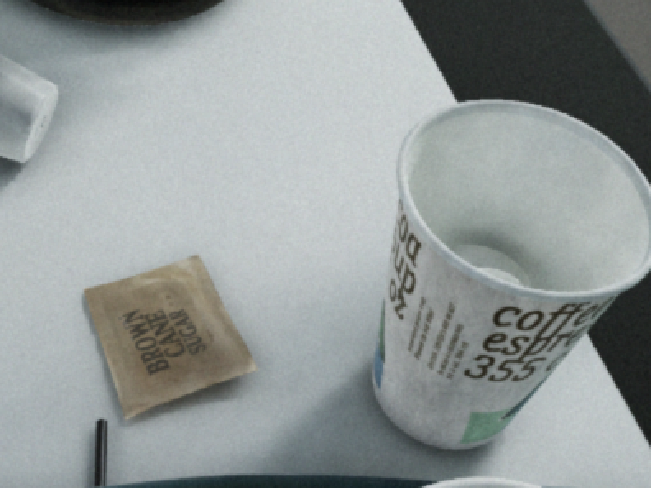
Query: From where this photo was taken, how far away is the coffee cup at pixel (454, 155)?
Result: 373 millimetres
Query: From where this photo was taken, how far away is the tipped pod at pixel (15, 99)?
Result: 434 millimetres
Query: From where this photo was taken, how far away is pixel (22, 143)?
Result: 438 millimetres
Query: From where this photo was taken, how far away is the brown sugar packet at pixel (171, 314)?
Result: 414 millimetres
Query: From where this photo was taken, how far away is pixel (198, 482)?
Result: 341 millimetres
